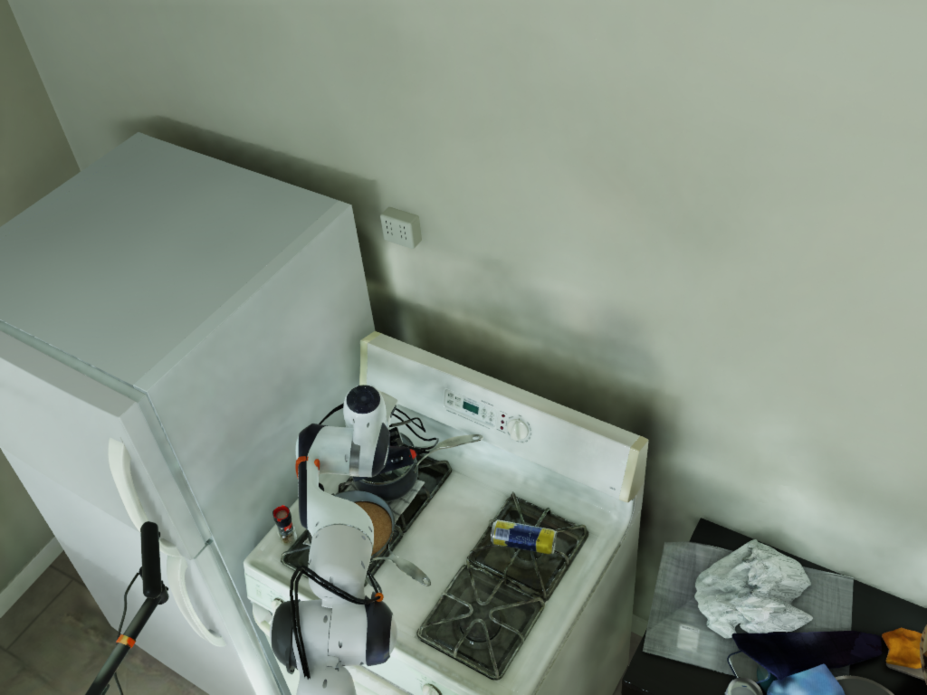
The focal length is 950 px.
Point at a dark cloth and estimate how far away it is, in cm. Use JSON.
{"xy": [779, 657], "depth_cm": 217.1}
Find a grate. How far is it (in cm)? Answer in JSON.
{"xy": [445, 620], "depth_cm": 210.8}
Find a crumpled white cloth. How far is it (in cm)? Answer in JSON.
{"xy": [760, 602], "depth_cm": 223.1}
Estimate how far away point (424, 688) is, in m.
2.10
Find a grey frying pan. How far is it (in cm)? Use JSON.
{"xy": [418, 575], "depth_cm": 209.9}
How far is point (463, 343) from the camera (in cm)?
255.2
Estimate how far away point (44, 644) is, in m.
3.19
